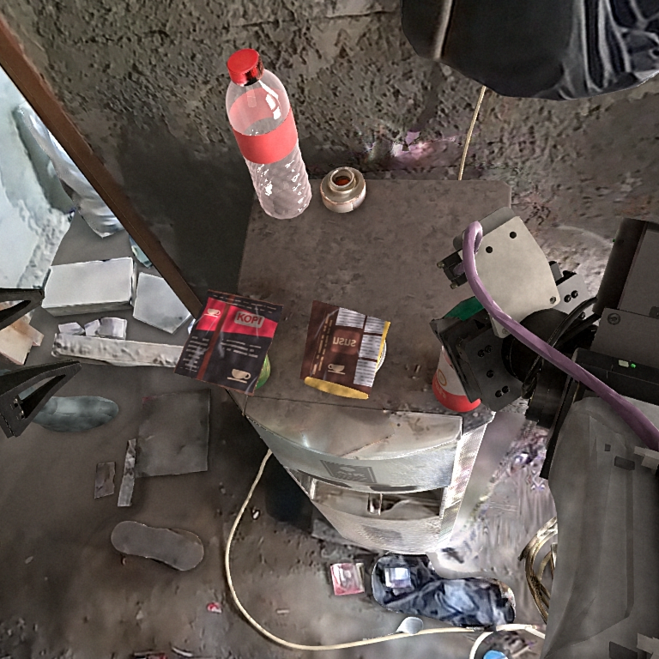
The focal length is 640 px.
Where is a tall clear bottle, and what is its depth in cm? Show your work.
Location: (272, 178)
Edge pixels: (242, 155), (297, 137)
Size in pixels = √((297 - 242)² + (155 - 137)²) = 58 px
Actual size ≈ 6.2 cm
Distance from the camera = focal length · actual size / size in pixels = 640 · 6.2 / 58 = 68.4 cm
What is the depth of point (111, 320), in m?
2.164
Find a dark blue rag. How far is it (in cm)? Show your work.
Location: (473, 607)
Edge pixels: (372, 573), (515, 608)
Size in pixels = √((515 - 372)² + (608 - 573)²) = 147 px
Actual size ≈ 33.3 cm
Distance from the camera = focal length · actual size / size in pixels = 640 · 33.3 / 147 = 145.0 cm
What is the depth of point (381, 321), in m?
0.603
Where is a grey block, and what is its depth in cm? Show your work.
Location: (103, 294)
Edge pixels: (86, 261), (91, 312)
Size in pixels = √((91 - 86)² + (312 - 261)²) = 51 px
Actual size ≈ 18.4 cm
Distance from the camera = focal length · actual size / size in pixels = 640 · 18.4 / 51 = 230.9 cm
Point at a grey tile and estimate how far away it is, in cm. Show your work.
Location: (173, 428)
Edge pixels: (170, 475), (173, 393)
Size in pixels = √((173 - 170)² + (475 - 393)²) = 82 px
Actual size ≈ 25.1 cm
Distance from the camera = focal length · actual size / size in pixels = 640 · 25.1 / 82 = 195.9 cm
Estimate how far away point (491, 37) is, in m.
0.539
